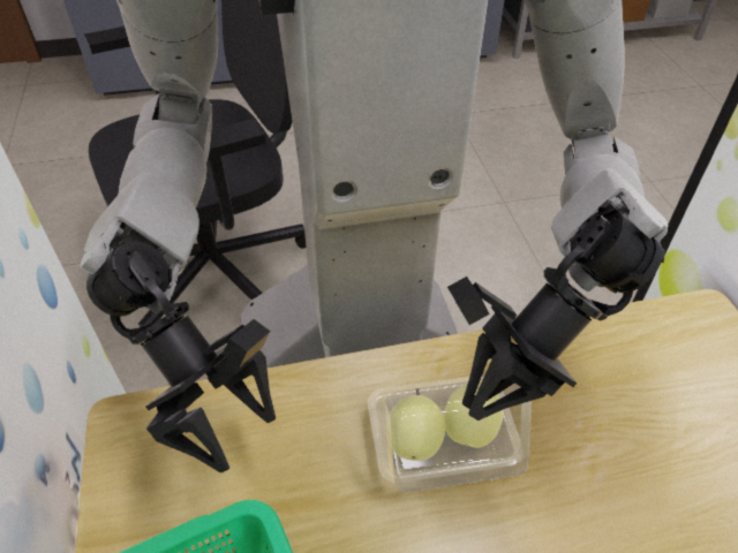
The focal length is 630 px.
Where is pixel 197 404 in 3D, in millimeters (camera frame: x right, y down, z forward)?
(-235, 177, 881)

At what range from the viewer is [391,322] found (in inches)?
41.55

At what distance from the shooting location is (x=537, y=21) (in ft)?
2.596

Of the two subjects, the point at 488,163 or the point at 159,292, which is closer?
the point at 159,292

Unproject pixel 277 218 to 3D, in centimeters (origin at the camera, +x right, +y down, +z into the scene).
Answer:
(-32.4, -20.6, 225.8)

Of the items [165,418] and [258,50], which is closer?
[165,418]

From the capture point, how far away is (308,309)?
4.522ft

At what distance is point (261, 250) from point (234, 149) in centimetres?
77.9

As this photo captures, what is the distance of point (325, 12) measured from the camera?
0.597 meters

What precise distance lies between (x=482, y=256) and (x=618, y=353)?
120.3cm

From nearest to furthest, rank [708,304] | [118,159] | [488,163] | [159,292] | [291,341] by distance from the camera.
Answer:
1. [159,292]
2. [708,304]
3. [291,341]
4. [118,159]
5. [488,163]

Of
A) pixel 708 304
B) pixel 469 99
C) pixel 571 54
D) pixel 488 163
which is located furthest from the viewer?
pixel 488 163

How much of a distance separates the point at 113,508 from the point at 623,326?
760 mm

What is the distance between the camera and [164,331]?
2.158 feet

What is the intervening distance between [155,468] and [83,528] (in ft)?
0.331

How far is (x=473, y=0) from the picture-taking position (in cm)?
61.9

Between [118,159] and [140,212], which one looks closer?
[140,212]

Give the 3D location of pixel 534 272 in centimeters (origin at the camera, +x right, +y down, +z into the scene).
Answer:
(54.6, -1.3, 207.9)

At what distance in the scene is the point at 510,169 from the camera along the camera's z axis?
96.78 inches

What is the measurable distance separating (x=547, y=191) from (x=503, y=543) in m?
1.811

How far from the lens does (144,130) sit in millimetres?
940

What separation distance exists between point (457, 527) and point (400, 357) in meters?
0.258

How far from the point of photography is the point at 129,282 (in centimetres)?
64.2
